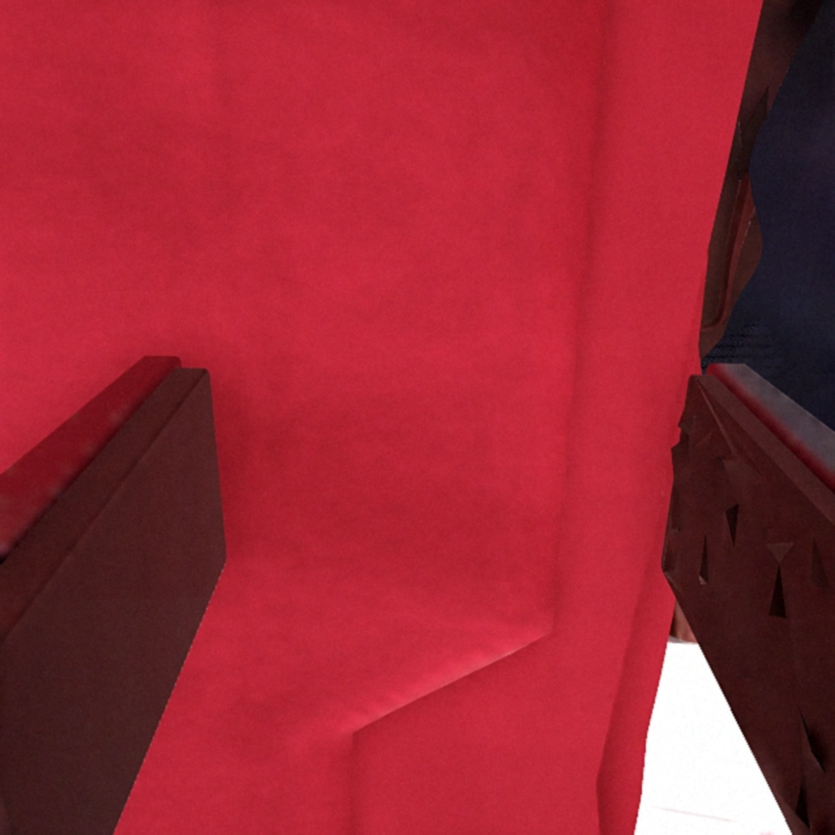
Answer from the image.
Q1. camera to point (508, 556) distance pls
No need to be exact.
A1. 0.09 m or so.

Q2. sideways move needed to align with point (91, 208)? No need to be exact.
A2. Around 0.04 m left.

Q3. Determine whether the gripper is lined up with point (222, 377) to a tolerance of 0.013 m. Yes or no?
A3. no

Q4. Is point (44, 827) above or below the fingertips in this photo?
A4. In the photo, point (44, 827) is below the fingertips.

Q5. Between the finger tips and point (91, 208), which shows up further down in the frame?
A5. The finger tips are further down in the frame.

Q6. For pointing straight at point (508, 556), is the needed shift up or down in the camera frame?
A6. Down, toward point (508, 556).

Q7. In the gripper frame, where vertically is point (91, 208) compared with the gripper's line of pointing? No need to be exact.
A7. You need 0.02 m up.

